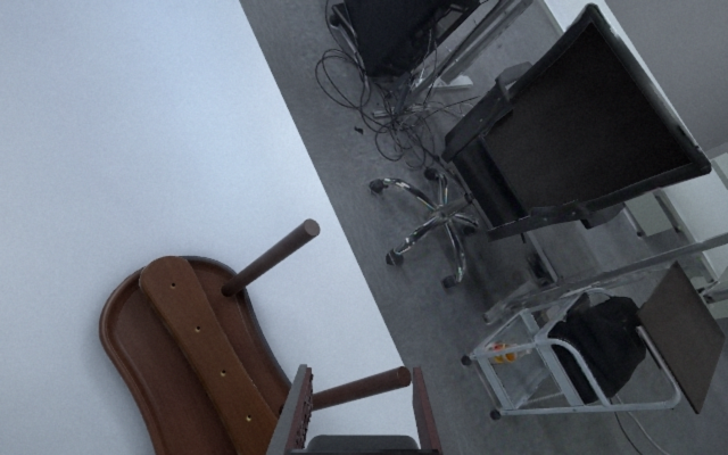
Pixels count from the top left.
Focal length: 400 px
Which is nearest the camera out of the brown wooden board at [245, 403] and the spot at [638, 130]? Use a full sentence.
For the brown wooden board at [245, 403] versus the spot at [638, 130], closer to the camera is the brown wooden board at [245, 403].
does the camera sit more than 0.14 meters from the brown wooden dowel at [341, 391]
yes
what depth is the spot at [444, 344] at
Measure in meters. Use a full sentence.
The estimated depth of the spot at [444, 344] from the camera is 1.555 meters.
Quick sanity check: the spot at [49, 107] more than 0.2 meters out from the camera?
yes
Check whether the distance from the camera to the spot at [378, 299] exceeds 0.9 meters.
yes
